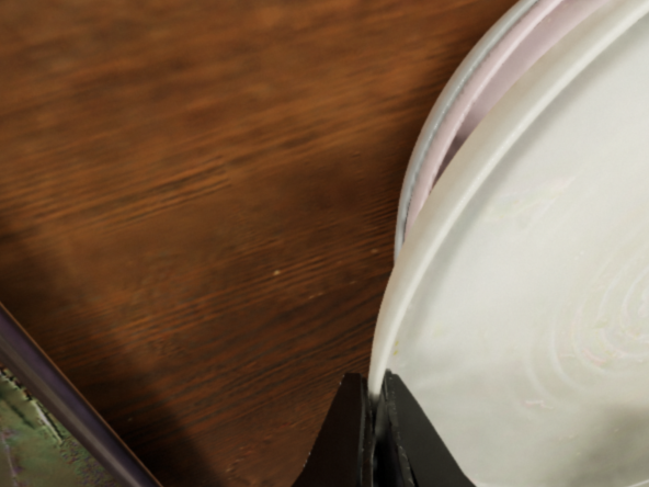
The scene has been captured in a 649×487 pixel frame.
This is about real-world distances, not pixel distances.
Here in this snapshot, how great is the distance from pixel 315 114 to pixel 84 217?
7.5 centimetres

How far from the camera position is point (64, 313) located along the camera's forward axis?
17.9 cm

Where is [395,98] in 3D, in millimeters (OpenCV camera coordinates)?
(22, -45, 173)

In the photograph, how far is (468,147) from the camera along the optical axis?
0.093m

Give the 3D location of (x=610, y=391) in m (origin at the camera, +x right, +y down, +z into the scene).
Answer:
(0.082, 0.043, 0.158)

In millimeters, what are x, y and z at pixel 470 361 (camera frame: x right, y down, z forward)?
(36, 29, 134)

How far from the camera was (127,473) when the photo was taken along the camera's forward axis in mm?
197

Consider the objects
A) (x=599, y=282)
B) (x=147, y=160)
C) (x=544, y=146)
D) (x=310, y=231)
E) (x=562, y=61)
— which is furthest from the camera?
(x=310, y=231)

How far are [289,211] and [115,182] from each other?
5.4 cm

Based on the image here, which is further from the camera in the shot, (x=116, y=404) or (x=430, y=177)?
(x=116, y=404)

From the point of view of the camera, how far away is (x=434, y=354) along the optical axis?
13.0cm

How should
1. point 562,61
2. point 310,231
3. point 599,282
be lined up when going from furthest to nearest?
point 310,231 > point 599,282 > point 562,61

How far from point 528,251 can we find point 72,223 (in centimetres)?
12.7

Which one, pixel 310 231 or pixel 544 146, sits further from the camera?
pixel 310 231

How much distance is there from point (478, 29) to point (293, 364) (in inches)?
5.36

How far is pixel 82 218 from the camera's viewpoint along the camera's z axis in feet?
0.543

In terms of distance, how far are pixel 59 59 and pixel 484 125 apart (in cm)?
11.1

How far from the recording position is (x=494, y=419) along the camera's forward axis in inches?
5.90

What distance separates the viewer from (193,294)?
18.9 cm

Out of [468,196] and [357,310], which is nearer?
[468,196]

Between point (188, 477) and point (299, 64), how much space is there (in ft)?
0.565

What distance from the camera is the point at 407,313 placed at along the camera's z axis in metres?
0.120

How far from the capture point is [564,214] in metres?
0.117
